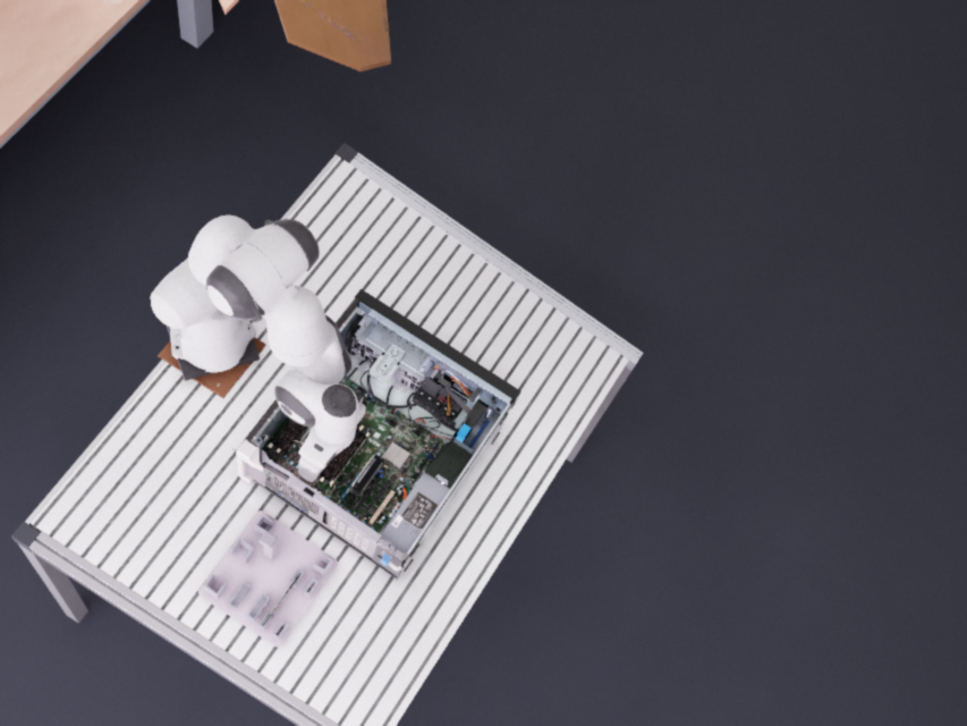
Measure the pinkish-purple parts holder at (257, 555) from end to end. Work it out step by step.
Real size: about 21.9 cm
Edge pixels: (239, 621), (297, 534)
Size in pixels = sqrt((297 - 239)^2 + (621 - 534)^2) = 105 px
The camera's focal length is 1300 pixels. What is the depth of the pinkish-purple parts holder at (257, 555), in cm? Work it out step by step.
Distance = focal length * real size / size in pixels = 1300 * 21.9 / 105 = 271.1 cm
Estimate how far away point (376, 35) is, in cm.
374.8
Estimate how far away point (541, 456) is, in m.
3.036
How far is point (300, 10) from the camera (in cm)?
372.6
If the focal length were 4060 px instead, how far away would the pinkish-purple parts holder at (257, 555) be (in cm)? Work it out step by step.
Distance = focal length * real size / size in pixels = 4060 * 21.9 / 105 = 846.8 cm
